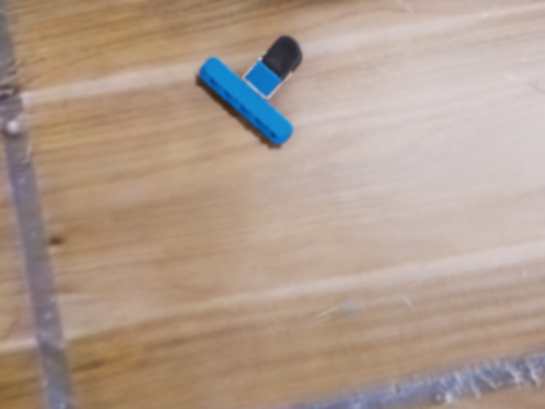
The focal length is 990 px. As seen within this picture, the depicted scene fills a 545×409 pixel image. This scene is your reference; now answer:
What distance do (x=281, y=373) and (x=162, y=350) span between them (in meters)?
0.09

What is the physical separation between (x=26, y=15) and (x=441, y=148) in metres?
0.32

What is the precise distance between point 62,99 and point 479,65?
0.31m

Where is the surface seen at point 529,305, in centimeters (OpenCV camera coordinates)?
(18.4, 7.2, 70.9)

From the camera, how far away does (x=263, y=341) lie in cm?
69.3

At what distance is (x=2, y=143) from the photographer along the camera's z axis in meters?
0.71

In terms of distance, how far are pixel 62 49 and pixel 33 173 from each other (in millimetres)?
94

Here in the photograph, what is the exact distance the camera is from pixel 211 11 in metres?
0.73

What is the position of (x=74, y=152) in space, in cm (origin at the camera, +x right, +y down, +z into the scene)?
(-14.2, -3.7, 71.0)

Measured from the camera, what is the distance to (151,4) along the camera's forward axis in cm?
73.4

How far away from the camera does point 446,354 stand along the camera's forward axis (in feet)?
2.29

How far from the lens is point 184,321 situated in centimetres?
69.3

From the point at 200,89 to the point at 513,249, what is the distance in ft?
0.83

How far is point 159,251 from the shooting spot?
0.70 m

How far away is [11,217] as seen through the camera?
2.294ft

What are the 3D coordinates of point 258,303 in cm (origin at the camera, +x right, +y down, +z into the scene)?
(-1.0, 7.0, 69.8)

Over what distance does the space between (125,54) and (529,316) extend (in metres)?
0.35

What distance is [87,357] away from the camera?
68.4 cm
